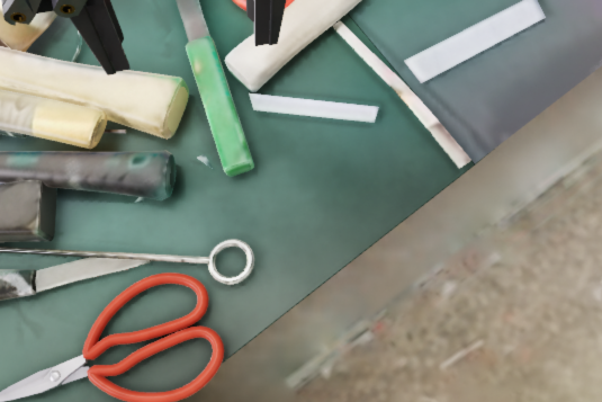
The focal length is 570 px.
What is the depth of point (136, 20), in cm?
47.7
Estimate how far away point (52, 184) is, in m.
0.416
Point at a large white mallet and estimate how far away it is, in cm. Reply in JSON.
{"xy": [57, 126], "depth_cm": 41.8}
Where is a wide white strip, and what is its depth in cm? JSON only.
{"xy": [436, 55], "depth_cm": 43.2}
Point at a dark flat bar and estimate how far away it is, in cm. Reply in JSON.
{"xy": [34, 219], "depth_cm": 40.6}
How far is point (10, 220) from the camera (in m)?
0.408
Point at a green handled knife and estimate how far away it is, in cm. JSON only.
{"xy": [224, 109], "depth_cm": 42.3}
